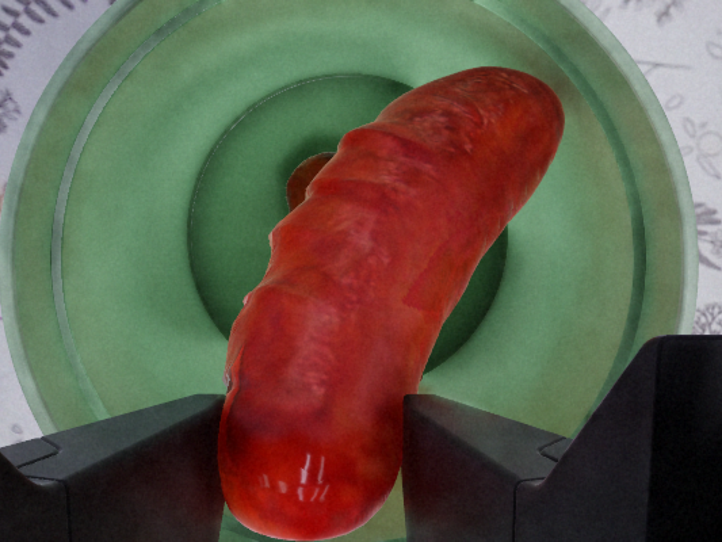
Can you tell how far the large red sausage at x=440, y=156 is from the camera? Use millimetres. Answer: 131 millimeters
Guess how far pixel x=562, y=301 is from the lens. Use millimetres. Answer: 196 millimeters
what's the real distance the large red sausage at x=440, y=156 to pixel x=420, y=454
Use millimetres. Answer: 53 millimeters
